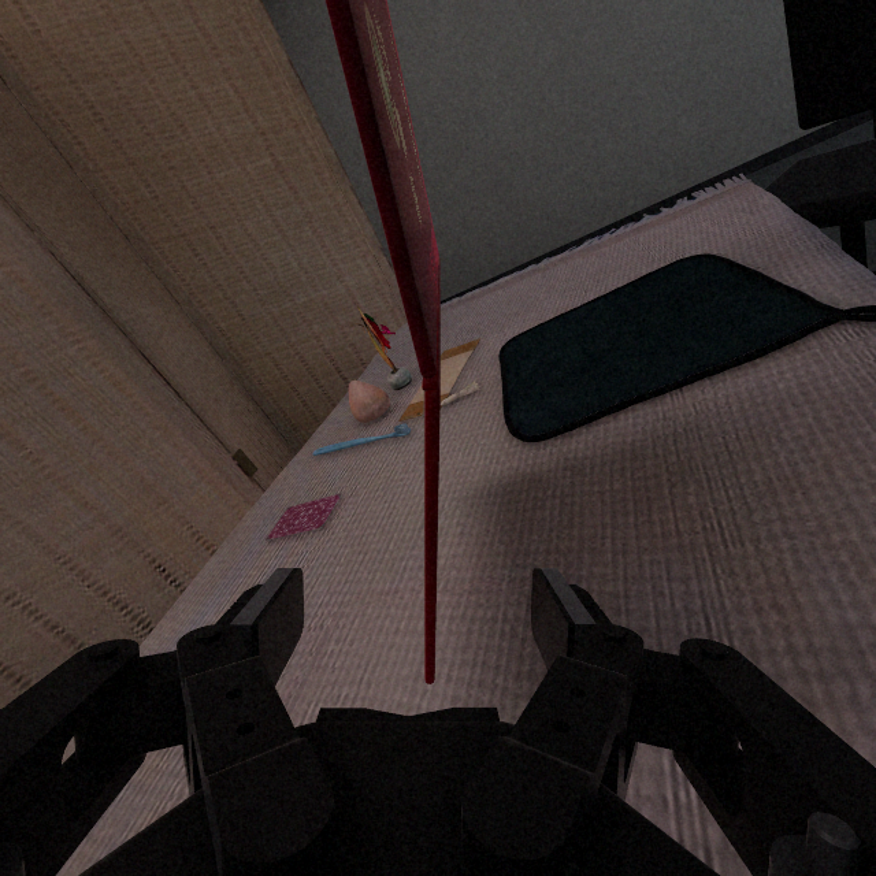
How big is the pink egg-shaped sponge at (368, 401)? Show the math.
Physical size ≈ 6.2 cm
Endpoints: (349, 401), (390, 401)
Apparent size = 390 - 349 = 41 px
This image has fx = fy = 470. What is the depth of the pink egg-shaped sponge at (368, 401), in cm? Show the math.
Distance = focal length · physical size / apparent size = 470 · 6.2 / 41 = 71.1 cm
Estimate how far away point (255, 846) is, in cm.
4.8
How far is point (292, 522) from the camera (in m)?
0.576
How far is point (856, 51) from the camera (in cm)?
126.2
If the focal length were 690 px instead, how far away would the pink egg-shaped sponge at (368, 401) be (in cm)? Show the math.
Distance = focal length · physical size / apparent size = 690 · 6.2 / 41 = 104.3 cm
